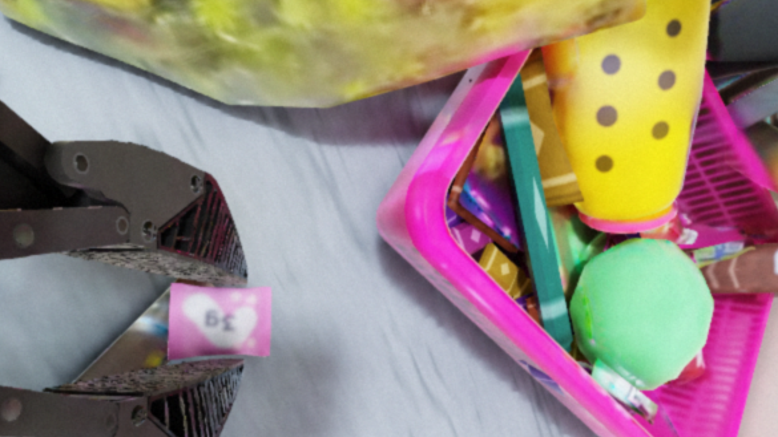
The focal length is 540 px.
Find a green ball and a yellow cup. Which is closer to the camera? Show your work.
Green ball: pixel (653, 291), depth ≈ 31.3 cm
Yellow cup: pixel (648, 98), depth ≈ 27.7 cm
Compare the depths: 27.7 < 31.3
Answer: yellow cup
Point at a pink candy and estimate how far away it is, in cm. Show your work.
Position in the image: (250, 330)
Edge pixels: (168, 321), (271, 321)
Size in the image = 271 − 168 = 103 px
True size ≈ 3.5 cm
Distance = focal length × true size / size in the image = 540 × 3.5 / 103 = 18.3 cm
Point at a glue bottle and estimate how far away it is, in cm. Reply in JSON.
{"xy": [773, 169], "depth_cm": 35.8}
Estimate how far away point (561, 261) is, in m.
0.357
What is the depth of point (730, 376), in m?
0.385
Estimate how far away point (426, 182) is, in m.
0.210
